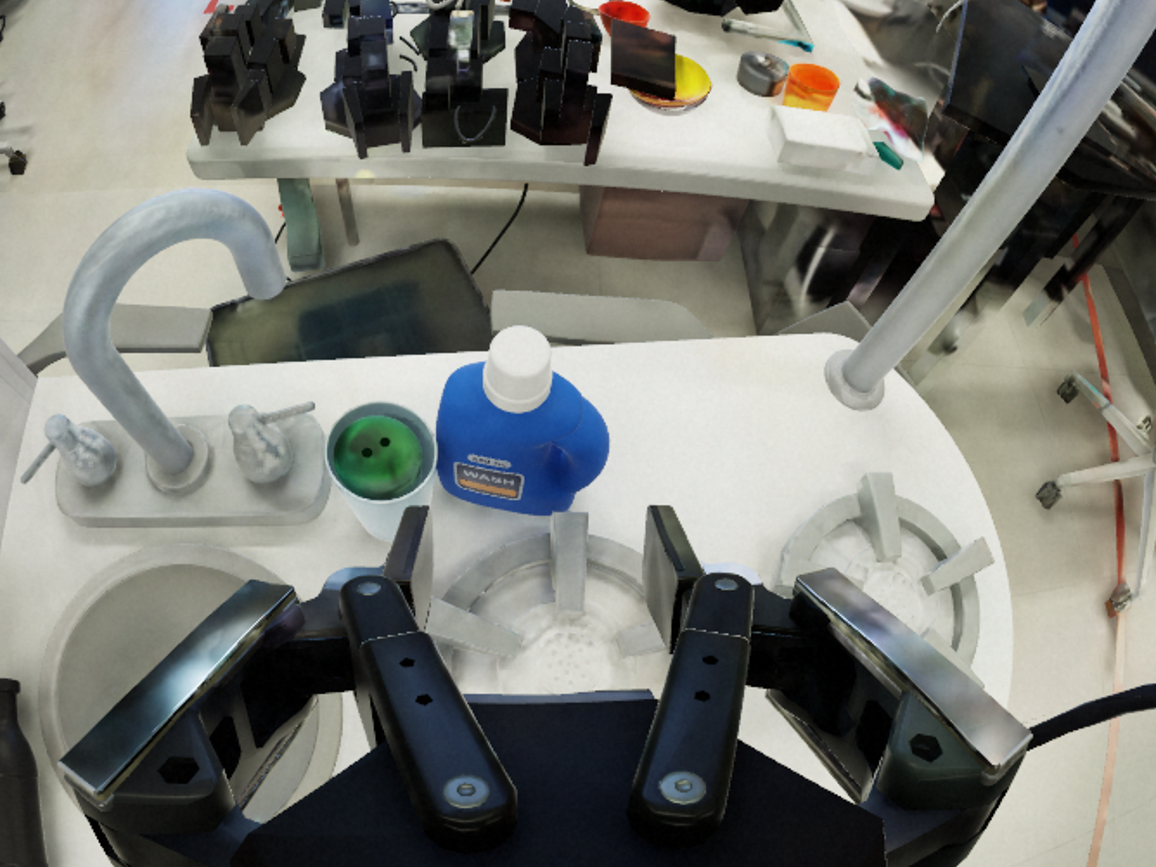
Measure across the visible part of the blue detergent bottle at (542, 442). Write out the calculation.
True span ≈ 7.1 cm
Endpoints: (436, 426), (608, 453)
Apparent span = √((608 - 436)² + (453 - 426)²) = 174 px
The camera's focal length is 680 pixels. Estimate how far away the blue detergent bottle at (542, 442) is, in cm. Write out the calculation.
Distance from the camera = focal length × true span / apparent span = 680 × 7.1 / 174 = 27.7 cm
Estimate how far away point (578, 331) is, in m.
0.672
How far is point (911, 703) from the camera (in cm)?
8.1
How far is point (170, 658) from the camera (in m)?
0.093
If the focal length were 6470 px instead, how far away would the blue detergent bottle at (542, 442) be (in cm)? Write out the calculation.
Distance from the camera = focal length × true span / apparent span = 6470 × 7.1 / 174 = 264.0 cm
